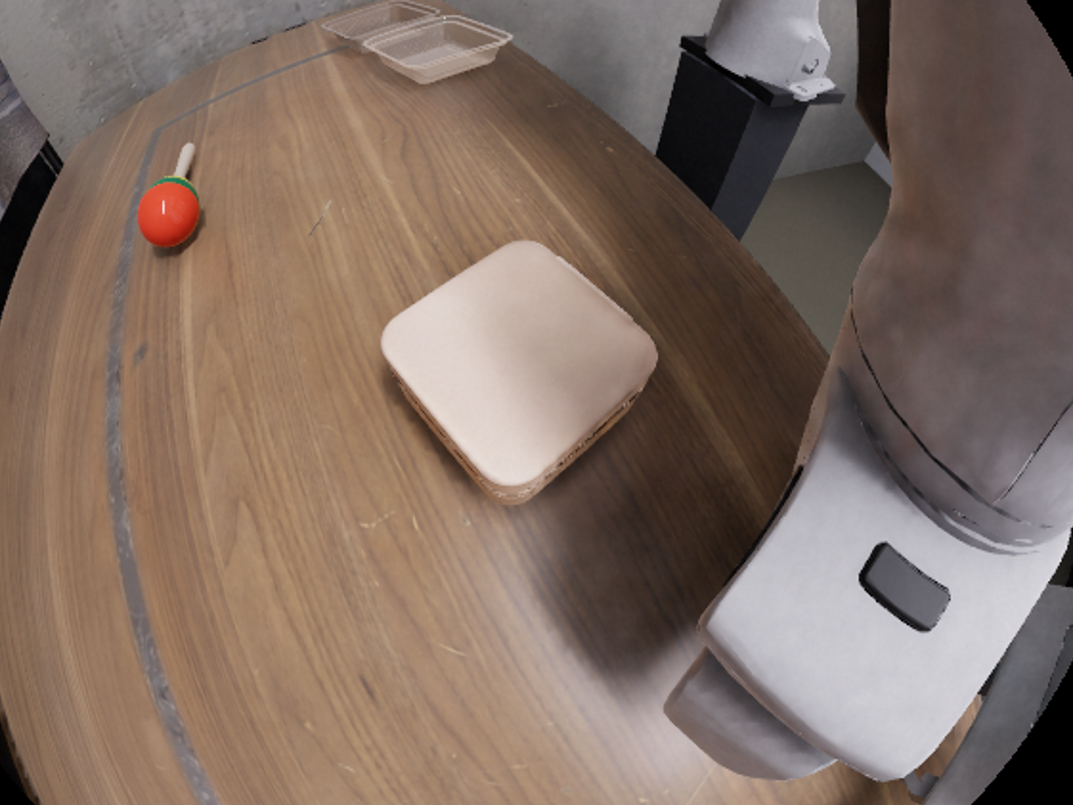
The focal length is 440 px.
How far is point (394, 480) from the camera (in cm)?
21.2
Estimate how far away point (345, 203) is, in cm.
30.6
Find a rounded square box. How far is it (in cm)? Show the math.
Pixel: (553, 343)
Opposite edges: (434, 433), (598, 289)
Apparent size = sqrt((598 - 434)**2 + (433 - 289)**2) = 218 px
Actual size ~ 10.0 cm
Distance = focal length * actual size / apparent size = 440 * 10.0 / 218 = 20.2 cm
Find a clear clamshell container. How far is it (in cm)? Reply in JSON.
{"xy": [394, 29], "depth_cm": 41.8}
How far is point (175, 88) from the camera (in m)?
0.49
